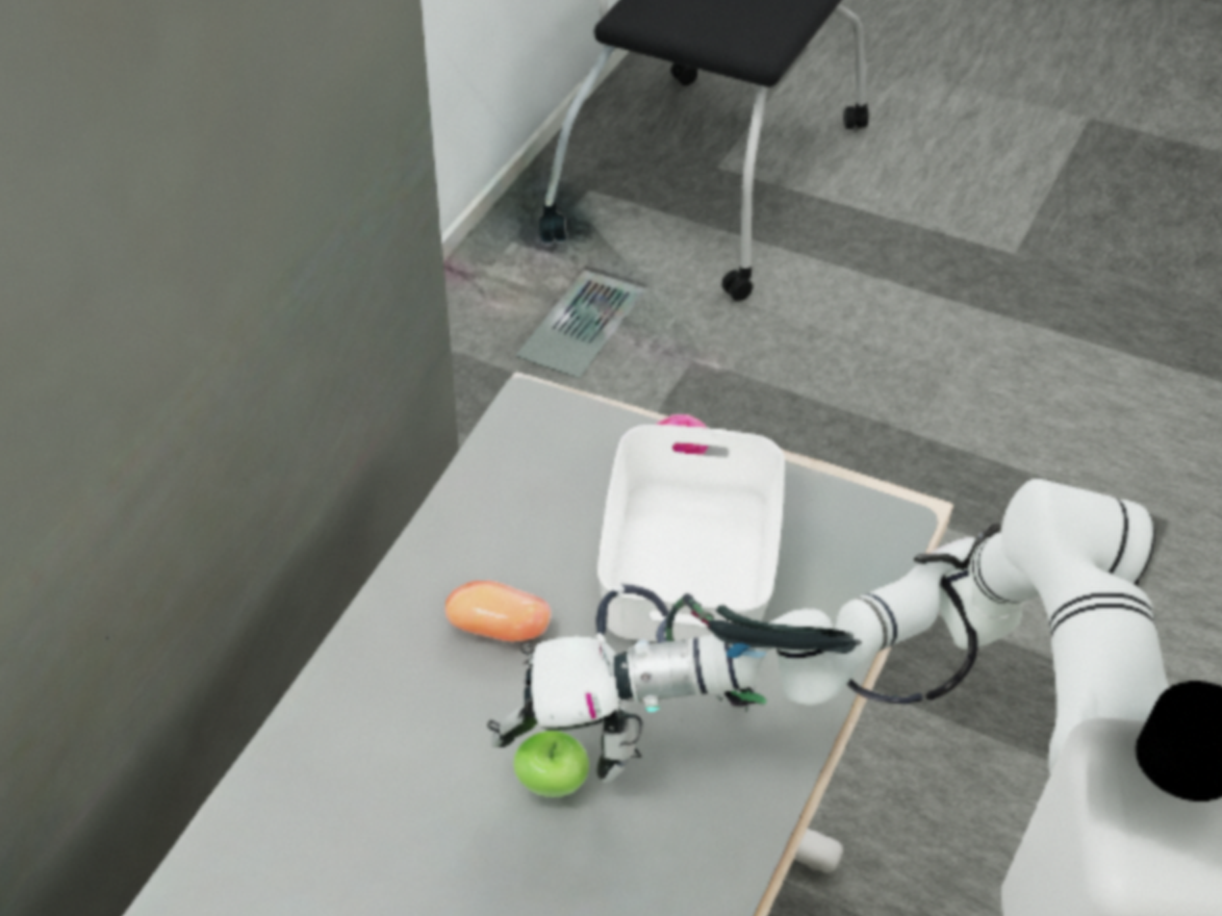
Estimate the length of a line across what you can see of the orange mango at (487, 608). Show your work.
True size ≈ 12.3 cm
Edge pixels: (448, 595), (547, 628)
Size in pixels = √((547 - 448)² + (628 - 595)²) = 104 px
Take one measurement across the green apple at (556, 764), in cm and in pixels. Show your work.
True size ≈ 8.0 cm
Edge pixels: (514, 764), (588, 764)
Size in pixels = 588 - 514 = 74 px
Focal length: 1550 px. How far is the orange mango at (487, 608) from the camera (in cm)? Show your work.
Distance from the camera = focal length · true size / size in pixels = 1550 · 12.3 / 104 = 183.3 cm
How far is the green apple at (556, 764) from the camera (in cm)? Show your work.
Distance from the camera = focal length · true size / size in pixels = 1550 · 8.0 / 74 = 167.6 cm
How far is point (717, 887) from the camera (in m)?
1.63
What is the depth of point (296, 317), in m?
1.94
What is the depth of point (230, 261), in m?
1.76
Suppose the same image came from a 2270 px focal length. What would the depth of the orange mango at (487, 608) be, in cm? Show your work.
Distance from the camera = focal length · true size / size in pixels = 2270 · 12.3 / 104 = 268.5 cm
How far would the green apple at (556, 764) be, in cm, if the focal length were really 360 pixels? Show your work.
Distance from the camera = focal length · true size / size in pixels = 360 · 8.0 / 74 = 38.9 cm
